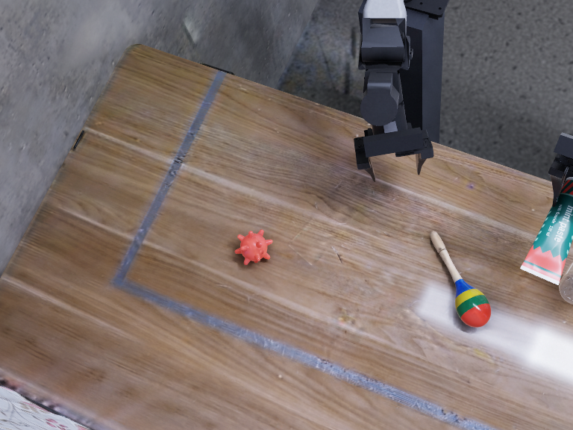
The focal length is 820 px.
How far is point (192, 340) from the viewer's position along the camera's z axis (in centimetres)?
152.4

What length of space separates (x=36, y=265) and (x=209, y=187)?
0.37 meters

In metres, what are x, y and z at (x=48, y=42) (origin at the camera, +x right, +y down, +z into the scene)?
(-0.439, -0.318, 1.525)

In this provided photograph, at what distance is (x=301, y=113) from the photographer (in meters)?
1.65

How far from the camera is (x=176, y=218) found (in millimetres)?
1612

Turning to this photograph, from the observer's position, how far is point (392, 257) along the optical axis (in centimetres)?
151.8

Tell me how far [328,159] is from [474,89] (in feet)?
3.66

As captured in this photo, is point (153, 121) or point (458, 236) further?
point (153, 121)

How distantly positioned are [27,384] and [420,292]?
2.458 ft

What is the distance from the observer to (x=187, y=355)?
4.971 feet

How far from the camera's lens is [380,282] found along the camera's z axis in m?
1.50

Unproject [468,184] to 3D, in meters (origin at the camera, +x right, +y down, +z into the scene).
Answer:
(0.341, -0.056, 1.542)

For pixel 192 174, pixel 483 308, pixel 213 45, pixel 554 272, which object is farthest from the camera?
pixel 213 45

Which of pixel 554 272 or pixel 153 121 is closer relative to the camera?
pixel 554 272

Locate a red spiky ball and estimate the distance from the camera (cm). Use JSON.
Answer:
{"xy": [252, 252], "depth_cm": 150.9}

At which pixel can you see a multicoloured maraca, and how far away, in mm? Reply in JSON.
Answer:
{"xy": [477, 302], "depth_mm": 1409}

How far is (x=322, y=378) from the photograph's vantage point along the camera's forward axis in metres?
1.46

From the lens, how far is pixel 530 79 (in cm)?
254.3

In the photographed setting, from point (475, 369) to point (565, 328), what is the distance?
170mm
